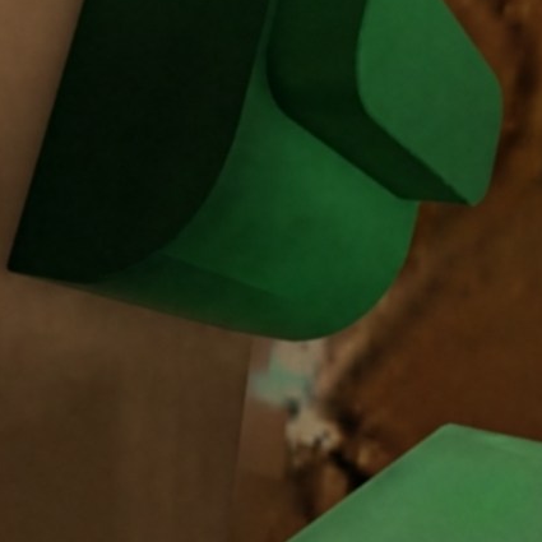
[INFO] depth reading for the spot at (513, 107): 16.6 centimeters
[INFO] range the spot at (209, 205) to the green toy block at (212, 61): 2.3 centimeters
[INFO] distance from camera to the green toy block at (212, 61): 12.5 centimeters
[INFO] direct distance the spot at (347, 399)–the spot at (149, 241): 7.9 centimeters
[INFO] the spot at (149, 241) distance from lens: 12.4 centimeters
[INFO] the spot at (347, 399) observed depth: 18.5 centimeters
